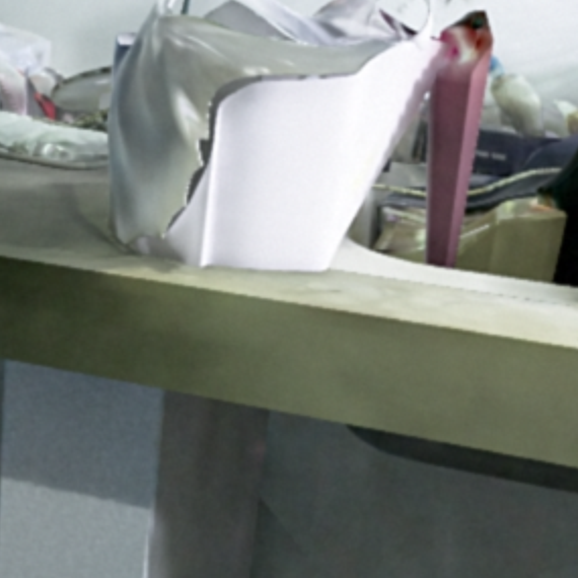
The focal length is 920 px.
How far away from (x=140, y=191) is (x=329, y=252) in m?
0.115

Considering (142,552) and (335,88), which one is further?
(142,552)

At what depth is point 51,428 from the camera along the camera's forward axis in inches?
23.18

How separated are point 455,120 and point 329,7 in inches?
5.01

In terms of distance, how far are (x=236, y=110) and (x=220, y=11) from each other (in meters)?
0.144

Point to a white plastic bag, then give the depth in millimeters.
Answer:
(276, 175), 510 millimeters

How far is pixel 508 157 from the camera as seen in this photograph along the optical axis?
0.967 metres

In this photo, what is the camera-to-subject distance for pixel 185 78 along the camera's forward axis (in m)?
0.494

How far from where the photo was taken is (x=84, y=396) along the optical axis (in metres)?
0.579

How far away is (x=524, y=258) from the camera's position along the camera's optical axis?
0.658 metres

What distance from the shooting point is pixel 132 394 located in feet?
1.881

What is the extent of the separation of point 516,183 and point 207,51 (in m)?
0.488

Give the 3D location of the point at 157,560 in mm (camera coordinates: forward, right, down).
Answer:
(628, -91, 183)

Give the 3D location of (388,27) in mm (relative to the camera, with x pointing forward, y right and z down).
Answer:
(583, 61, -165)

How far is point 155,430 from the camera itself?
0.578 m

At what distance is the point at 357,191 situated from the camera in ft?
1.841
